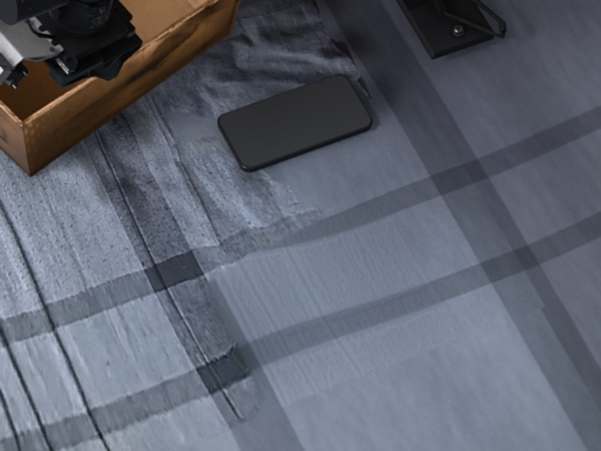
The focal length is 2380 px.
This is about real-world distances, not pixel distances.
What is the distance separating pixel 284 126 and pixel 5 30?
1.272ft

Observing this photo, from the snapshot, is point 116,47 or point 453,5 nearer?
point 116,47

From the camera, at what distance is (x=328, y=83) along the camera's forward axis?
2575mm

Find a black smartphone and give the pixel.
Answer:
(310, 117)

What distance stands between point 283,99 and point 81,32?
13.28 inches

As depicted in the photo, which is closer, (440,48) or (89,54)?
(89,54)

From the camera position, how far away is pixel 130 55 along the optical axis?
2.367m

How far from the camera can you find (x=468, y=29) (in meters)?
2.604

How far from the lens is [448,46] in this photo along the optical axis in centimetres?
258.9

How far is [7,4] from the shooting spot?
2.197 m

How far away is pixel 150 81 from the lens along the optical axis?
8.371 feet

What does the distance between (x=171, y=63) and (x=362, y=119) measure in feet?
0.700

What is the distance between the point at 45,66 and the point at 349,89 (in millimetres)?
330

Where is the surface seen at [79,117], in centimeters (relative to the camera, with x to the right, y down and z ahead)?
(-23.0, -11.3, 248.5)

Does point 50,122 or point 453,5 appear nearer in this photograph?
point 50,122

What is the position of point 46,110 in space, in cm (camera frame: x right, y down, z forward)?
(-25.7, -11.7, 241.8)

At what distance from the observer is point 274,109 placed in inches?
100.51

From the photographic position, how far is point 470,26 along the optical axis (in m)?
2.606
